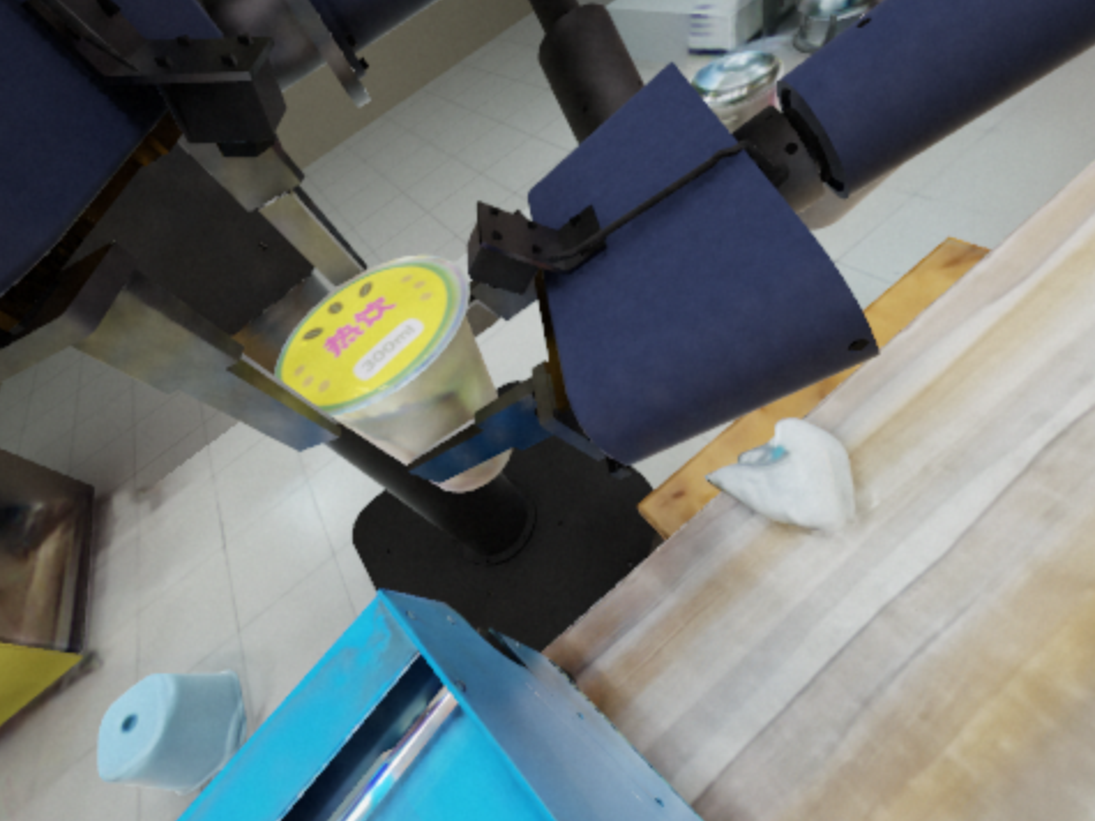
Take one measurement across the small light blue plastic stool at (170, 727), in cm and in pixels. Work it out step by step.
Real size ≈ 30.8 cm
Edge pixels: (167, 673), (174, 790)
Size in pixels = √((174 - 167)² + (790 - 673)²) = 117 px
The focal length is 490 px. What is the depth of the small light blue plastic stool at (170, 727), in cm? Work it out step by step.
Distance = focal length × real size / size in pixels = 490 × 30.8 / 117 = 129.0 cm
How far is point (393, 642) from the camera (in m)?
0.25
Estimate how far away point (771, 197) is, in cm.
14.0
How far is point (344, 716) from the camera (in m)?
0.24
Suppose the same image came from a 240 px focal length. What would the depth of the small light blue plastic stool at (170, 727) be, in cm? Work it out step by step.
Distance = focal length × real size / size in pixels = 240 × 30.8 / 117 = 63.2 cm
